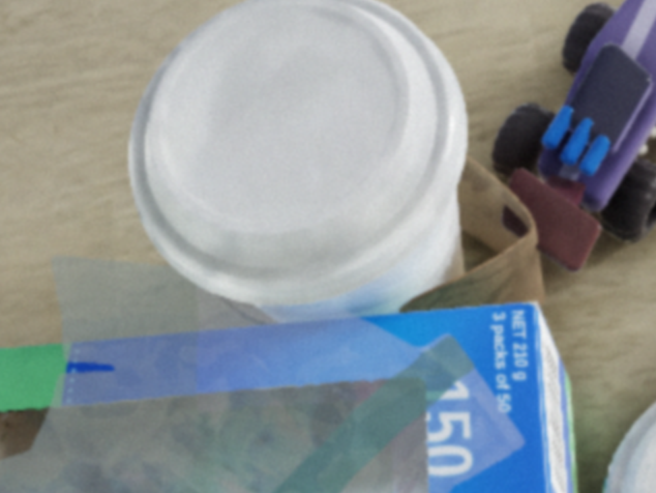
<question>Say the depth of the spot at 249,106. (in centimetres)</question>
<answer>42.0 centimetres, roughly.</answer>
<question>From the camera's point of view, is the toy car at 586,135 more than 80 centimetres away? Answer yes or no.</question>
<answer>no</answer>
<question>Distance to the spot at 530,131 exceeds distance to the spot at 400,206 by how much? (in centimetres)</question>
<answer>Roughly 10.5 centimetres farther from the camera.</answer>
<question>For this image, is the camera closer to the spot at 363,160 or not, when compared with the spot at 176,17? Answer yes or no.</question>
<answer>yes</answer>
<question>What's the distance to the spot at 79,59 from the camera position? (in centimetres)</question>
<answer>The depth is 59.9 centimetres.</answer>
<question>distance camera the spot at 363,268
(in centimetres)</question>
<answer>The camera is 41.0 centimetres from the spot at 363,268.</answer>
